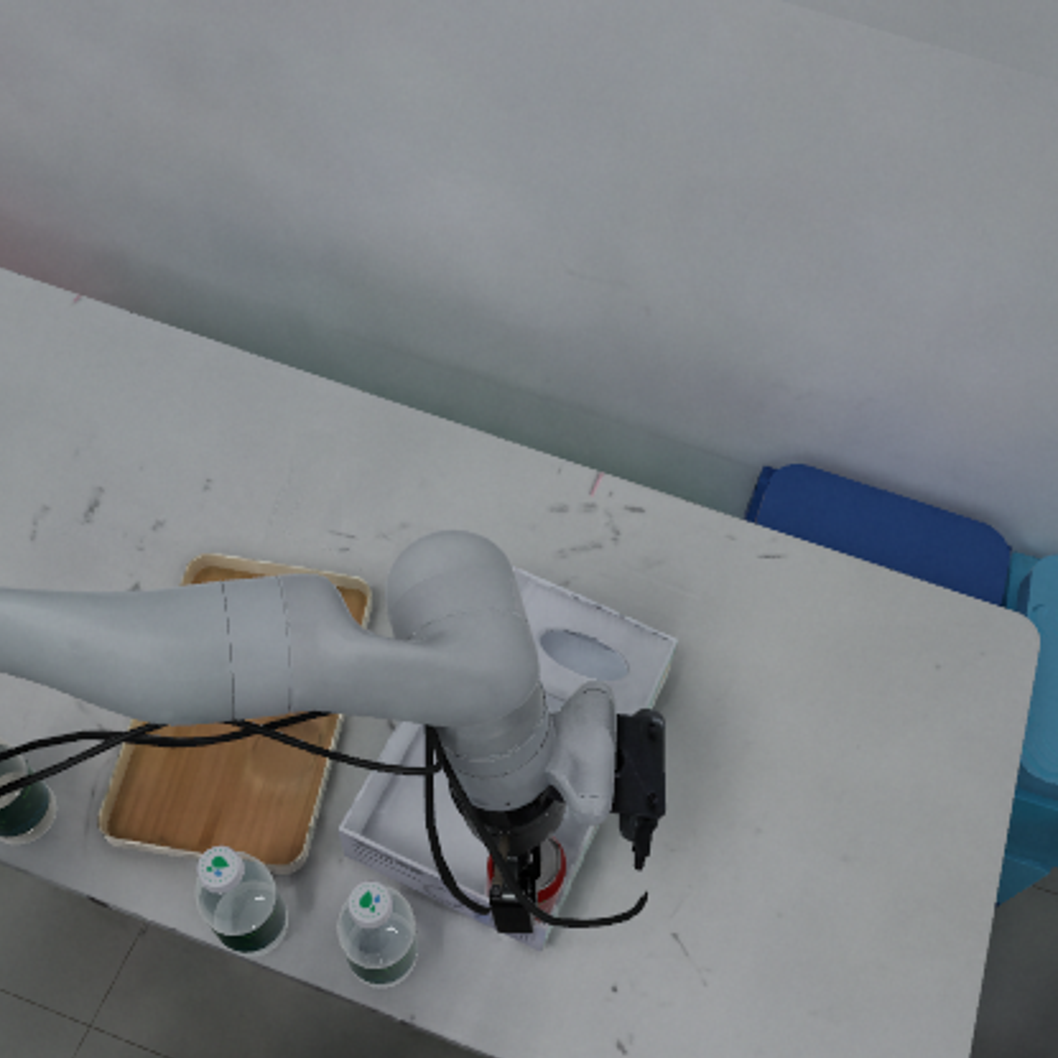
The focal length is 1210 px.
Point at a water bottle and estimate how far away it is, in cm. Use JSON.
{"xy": [396, 954], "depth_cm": 94.6}
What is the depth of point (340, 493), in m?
1.290
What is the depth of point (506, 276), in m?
1.344
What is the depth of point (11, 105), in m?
1.394
